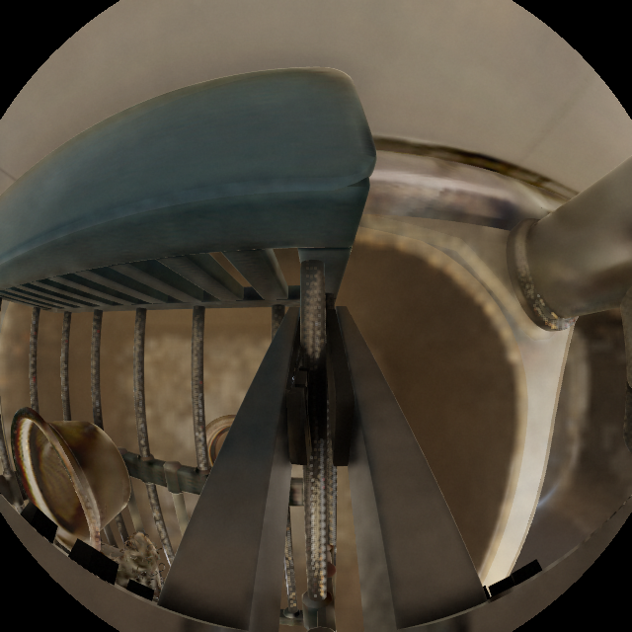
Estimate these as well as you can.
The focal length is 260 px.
> Depth estimate for the drain rack at [154, 239], please.
~1.7 in.
> Which is farther from the spot the photo was taken from, pixel [367, 552] or pixel [531, 492]?
Pixel [531, 492].
> Looking at this photo, is pixel [203, 489] or pixel [45, 322] farther from where the picture was taken?
Pixel [45, 322].
